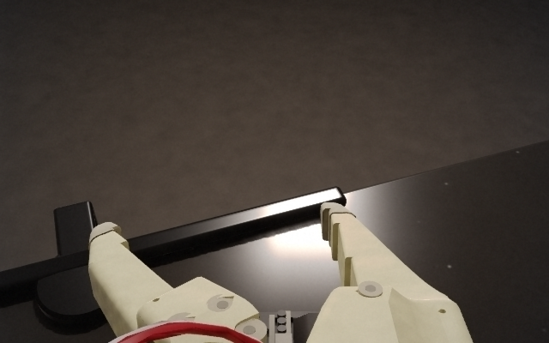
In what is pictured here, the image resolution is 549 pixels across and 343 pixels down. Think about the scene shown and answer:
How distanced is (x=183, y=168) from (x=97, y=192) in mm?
194

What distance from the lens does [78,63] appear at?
169.0cm

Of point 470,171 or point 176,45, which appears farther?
point 176,45

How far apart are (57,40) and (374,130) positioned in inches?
38.21

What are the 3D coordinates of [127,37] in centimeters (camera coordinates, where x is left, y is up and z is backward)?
(43.2, 39.4, -178.9)

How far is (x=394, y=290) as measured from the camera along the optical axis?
5.35 inches

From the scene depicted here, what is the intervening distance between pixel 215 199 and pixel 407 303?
1.18m

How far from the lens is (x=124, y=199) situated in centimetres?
131.1

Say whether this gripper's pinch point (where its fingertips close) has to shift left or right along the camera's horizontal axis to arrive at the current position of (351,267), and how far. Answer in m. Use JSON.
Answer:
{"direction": "right", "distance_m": 0.019}

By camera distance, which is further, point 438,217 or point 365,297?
point 438,217

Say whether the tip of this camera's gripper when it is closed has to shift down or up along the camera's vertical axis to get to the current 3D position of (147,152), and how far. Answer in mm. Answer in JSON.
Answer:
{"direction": "up", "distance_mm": 59}

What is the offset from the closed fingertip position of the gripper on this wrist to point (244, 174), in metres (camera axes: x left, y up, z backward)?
(0.071, 0.007, -1.156)

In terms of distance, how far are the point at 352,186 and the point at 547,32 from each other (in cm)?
89.4

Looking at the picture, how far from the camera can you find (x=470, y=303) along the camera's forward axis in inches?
9.94

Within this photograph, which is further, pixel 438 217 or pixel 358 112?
pixel 358 112

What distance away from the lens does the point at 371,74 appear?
1642 millimetres

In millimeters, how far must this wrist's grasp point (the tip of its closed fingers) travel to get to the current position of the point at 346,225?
29

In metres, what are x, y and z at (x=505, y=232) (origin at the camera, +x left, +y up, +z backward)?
(-0.106, -0.028, -0.280)

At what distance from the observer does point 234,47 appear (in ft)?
5.72

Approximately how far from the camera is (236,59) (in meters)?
1.70

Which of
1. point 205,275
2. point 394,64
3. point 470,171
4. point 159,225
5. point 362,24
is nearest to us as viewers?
point 205,275

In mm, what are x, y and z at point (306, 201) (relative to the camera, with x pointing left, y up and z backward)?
(-15, -14, -286)

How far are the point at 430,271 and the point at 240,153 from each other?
116.1 cm

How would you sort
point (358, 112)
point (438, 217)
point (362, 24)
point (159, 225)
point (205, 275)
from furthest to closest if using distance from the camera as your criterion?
point (362, 24) > point (358, 112) > point (159, 225) > point (438, 217) > point (205, 275)

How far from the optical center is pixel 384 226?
28.3cm

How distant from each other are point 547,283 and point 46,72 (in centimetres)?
161.5

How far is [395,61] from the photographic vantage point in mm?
1685
